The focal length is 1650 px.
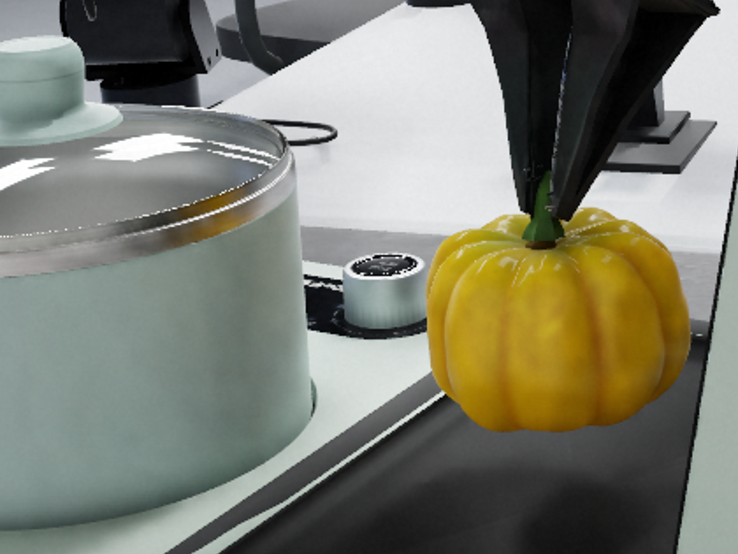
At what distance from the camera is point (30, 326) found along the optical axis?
19.47 inches

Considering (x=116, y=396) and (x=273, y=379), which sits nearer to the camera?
(x=116, y=396)

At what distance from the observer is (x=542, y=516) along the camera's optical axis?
1.682ft

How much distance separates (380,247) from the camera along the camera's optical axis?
3.018 ft

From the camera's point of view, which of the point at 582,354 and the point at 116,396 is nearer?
the point at 582,354

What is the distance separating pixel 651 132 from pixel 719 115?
8.0 centimetres

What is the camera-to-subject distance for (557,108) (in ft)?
1.69

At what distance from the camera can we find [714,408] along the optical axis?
1.090 ft

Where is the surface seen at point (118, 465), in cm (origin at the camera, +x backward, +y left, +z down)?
(-51.4, 7.5, 5.6)

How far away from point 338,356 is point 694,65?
0.67 meters

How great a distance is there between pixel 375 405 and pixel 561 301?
122 millimetres

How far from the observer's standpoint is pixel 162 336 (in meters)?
0.51

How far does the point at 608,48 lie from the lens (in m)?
0.48

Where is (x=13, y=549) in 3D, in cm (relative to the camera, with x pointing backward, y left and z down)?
(-50.5, 10.3, 7.9)

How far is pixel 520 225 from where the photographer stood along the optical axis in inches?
20.48

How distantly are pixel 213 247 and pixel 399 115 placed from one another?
665mm

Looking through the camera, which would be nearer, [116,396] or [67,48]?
[116,396]
